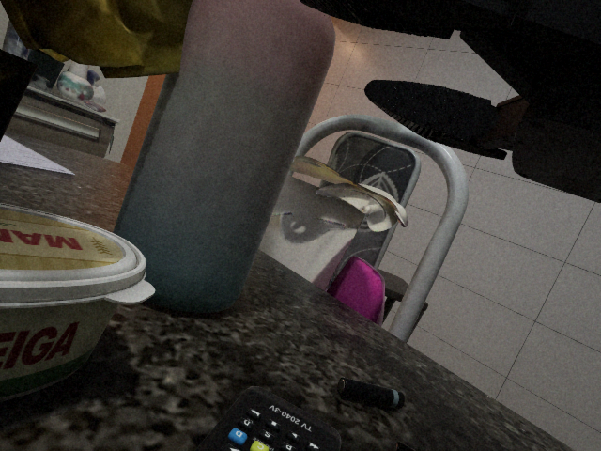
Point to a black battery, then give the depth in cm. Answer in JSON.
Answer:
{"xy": [373, 394], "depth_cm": 22.0}

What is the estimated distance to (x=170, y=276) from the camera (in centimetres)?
22.7

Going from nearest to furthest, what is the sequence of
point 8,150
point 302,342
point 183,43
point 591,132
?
point 591,132
point 183,43
point 302,342
point 8,150

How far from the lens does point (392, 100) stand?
24.0cm

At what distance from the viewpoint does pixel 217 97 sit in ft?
0.695

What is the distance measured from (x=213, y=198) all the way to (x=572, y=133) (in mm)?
177

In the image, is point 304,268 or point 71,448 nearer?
point 71,448

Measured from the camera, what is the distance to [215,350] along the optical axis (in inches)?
8.39

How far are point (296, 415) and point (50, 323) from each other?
98 mm

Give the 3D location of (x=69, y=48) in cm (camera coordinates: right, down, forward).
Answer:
(-11.1, -8.5, 17.4)

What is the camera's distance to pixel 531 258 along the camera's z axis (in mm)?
1822

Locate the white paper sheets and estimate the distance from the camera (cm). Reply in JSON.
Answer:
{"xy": [21, 154], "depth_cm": 48.1}

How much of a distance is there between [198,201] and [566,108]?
0.599 ft

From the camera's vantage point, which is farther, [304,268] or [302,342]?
[304,268]

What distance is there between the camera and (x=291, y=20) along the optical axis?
21.2cm

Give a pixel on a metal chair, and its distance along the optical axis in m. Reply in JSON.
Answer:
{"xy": [424, 271], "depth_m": 0.504}

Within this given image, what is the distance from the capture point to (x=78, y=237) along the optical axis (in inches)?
6.22

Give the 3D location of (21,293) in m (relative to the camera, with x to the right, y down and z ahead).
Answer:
(-0.083, 0.020, 0.107)

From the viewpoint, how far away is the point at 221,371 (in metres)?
0.196

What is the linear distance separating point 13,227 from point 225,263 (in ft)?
0.391
